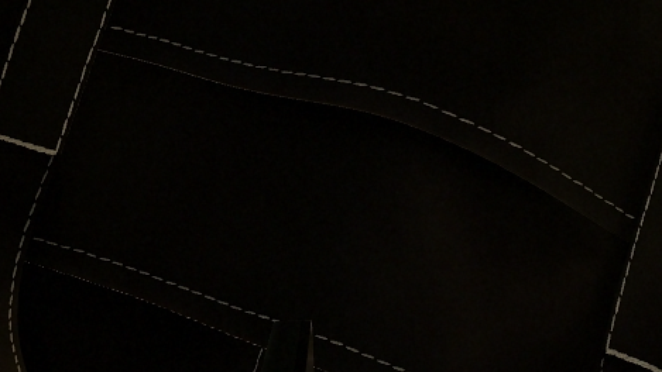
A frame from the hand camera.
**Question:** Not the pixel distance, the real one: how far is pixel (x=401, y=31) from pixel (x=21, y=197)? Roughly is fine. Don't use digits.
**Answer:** fourteen centimetres

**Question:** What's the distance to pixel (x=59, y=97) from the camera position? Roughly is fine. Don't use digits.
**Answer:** thirty centimetres

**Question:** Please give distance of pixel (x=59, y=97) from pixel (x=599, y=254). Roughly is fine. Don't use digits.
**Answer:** twenty centimetres

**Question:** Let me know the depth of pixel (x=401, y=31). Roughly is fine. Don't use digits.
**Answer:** twenty-nine centimetres

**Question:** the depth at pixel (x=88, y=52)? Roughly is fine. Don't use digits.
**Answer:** thirty centimetres

